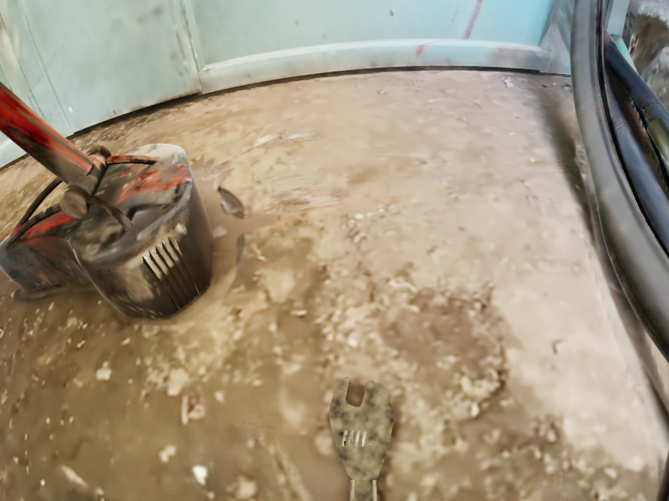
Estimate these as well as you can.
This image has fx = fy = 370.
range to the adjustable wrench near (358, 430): 183 mm
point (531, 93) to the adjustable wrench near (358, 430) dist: 463 mm
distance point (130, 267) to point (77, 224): 82 mm
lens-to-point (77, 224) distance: 237 mm
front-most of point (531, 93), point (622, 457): point (622, 457)
